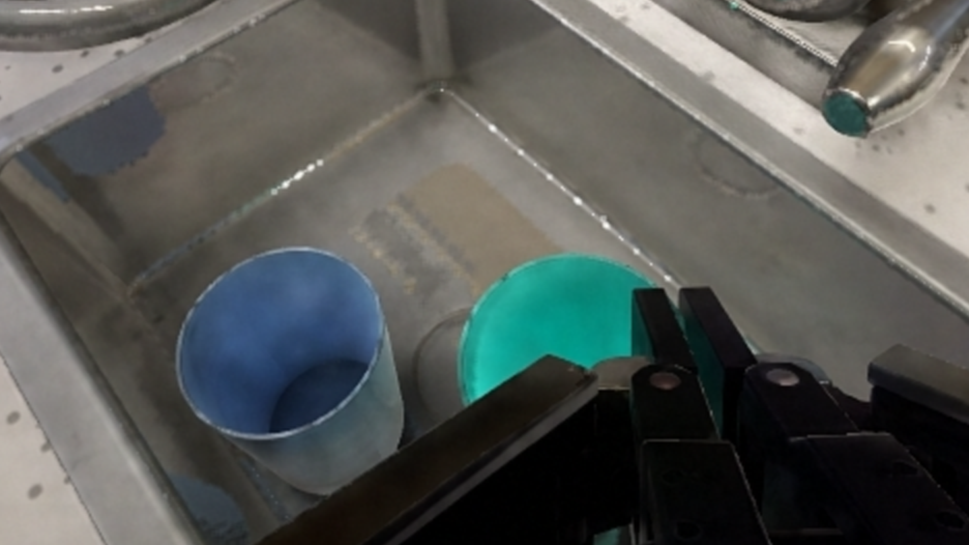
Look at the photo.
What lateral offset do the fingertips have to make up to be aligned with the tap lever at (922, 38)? Right: 5.4 centimeters.
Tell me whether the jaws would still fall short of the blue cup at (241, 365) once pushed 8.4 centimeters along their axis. No.
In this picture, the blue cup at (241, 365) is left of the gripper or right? Left.
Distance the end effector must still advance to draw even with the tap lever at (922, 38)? 1.2 centimeters.
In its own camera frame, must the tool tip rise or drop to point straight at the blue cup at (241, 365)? Down.
